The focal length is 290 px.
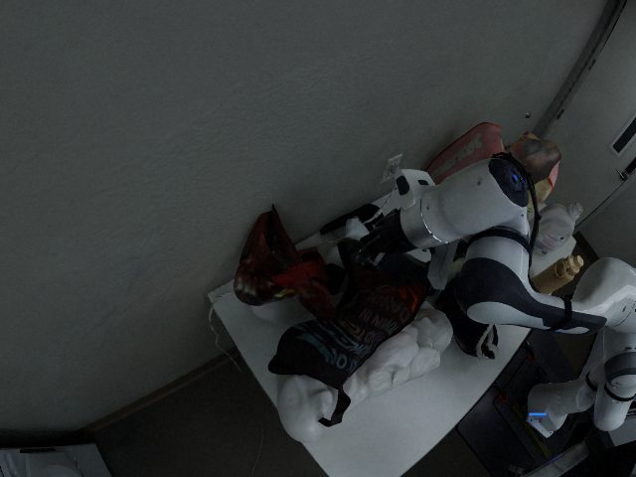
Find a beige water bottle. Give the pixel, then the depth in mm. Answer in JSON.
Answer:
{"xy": [546, 281], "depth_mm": 804}

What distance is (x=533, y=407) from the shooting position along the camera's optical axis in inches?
26.18

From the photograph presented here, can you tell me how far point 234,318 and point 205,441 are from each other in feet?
3.676

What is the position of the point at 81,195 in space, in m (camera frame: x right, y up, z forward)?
(-0.354, 0.065, 0.329)

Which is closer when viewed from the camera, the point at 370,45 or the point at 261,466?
the point at 370,45

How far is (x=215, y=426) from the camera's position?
1324mm

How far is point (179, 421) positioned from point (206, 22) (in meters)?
1.812

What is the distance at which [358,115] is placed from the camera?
60.5 cm

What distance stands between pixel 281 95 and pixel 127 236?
37.3 centimetres

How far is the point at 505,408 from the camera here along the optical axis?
2.363 feet

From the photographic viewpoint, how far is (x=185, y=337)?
965 mm

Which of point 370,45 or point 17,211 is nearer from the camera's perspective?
point 17,211

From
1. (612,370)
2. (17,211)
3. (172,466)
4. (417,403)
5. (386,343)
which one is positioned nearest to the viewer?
(17,211)

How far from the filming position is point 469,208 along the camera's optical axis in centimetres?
31.5

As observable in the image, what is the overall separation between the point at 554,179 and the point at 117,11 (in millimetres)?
1199

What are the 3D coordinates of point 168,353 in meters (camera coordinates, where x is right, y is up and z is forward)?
(-0.597, -0.458, 0.983)

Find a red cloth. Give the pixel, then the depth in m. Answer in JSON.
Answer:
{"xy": [256, 257], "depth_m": 0.661}

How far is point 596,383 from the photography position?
0.470 m

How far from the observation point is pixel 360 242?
72.5 cm
